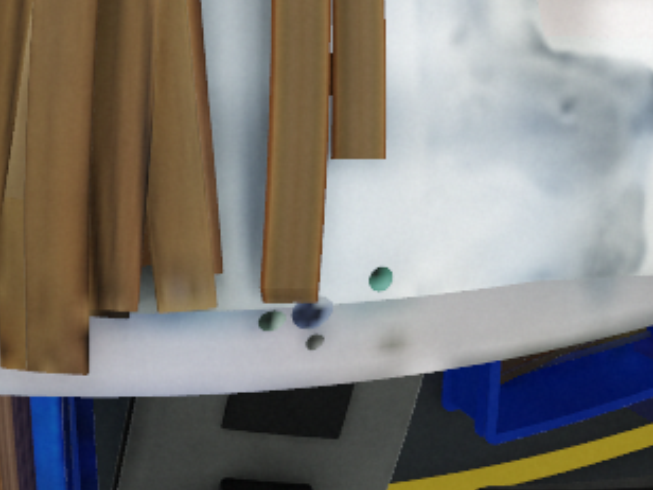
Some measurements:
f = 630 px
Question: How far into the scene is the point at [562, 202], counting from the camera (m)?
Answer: 0.222

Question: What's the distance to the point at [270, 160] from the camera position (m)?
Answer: 0.180

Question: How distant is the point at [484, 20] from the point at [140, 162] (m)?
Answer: 0.123

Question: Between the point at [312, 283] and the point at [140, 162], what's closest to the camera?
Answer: point at [140, 162]

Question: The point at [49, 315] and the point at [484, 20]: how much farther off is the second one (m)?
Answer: 0.040

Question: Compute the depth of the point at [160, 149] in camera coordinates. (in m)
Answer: 0.171

